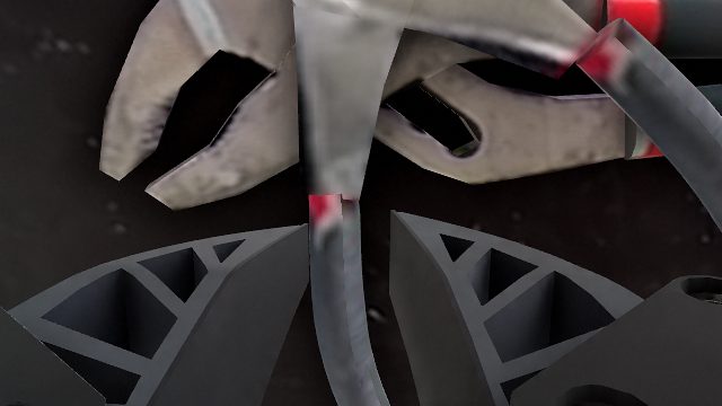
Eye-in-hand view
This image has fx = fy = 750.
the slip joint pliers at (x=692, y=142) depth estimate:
14.2 cm
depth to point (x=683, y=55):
15.4 cm
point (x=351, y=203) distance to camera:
14.9 cm
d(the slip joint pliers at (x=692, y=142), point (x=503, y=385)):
9.5 cm
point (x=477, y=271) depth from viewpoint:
9.6 cm
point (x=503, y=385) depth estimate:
6.7 cm
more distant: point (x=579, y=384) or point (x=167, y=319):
point (x=167, y=319)
